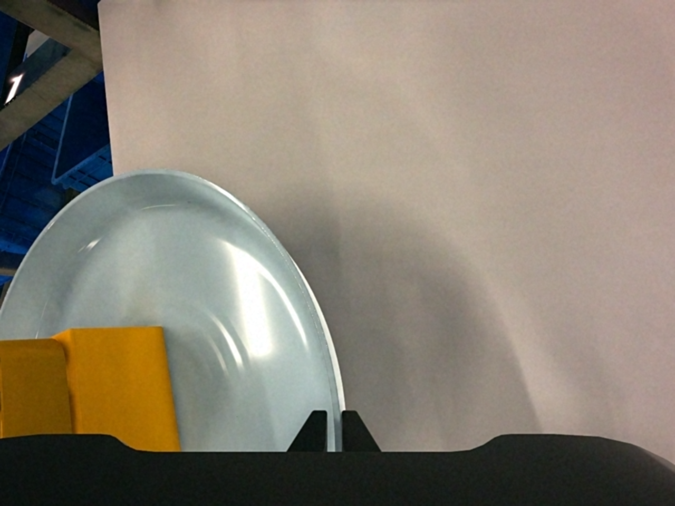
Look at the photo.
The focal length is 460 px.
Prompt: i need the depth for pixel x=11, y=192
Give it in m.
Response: 1.128

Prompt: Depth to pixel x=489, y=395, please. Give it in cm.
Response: 15.4

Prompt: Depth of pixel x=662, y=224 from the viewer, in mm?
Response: 136

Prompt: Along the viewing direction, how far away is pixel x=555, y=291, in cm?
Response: 14.8

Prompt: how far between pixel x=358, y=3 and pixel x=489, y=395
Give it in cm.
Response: 16.9

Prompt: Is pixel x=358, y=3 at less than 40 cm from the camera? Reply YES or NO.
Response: YES

